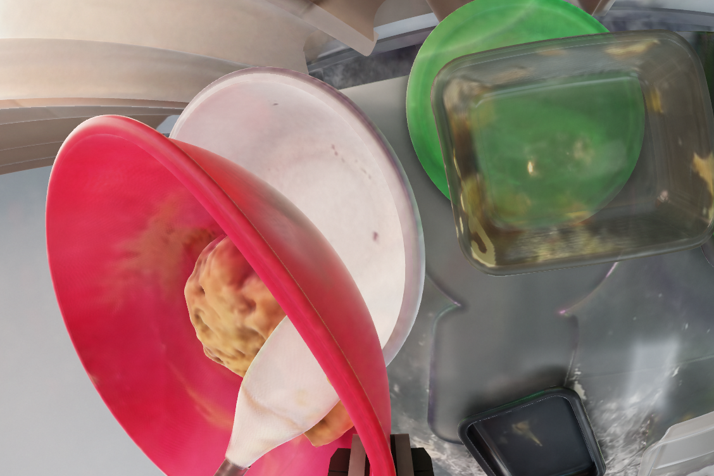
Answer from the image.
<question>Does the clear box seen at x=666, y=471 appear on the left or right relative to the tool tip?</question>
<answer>right</answer>
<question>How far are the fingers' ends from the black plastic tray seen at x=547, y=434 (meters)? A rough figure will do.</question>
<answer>0.30</answer>
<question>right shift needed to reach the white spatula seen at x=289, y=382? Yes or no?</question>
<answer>No.</answer>
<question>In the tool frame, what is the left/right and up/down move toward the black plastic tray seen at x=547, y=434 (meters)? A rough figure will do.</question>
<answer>right 0.19 / down 0.18</answer>
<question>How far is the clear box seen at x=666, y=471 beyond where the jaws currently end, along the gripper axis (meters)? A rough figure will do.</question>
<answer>0.07</answer>
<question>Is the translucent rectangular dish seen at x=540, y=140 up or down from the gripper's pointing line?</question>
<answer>up</answer>
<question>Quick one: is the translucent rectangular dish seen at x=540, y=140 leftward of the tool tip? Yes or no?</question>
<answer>No.</answer>
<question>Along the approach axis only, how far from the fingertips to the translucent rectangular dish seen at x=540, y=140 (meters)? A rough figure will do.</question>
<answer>0.15</answer>
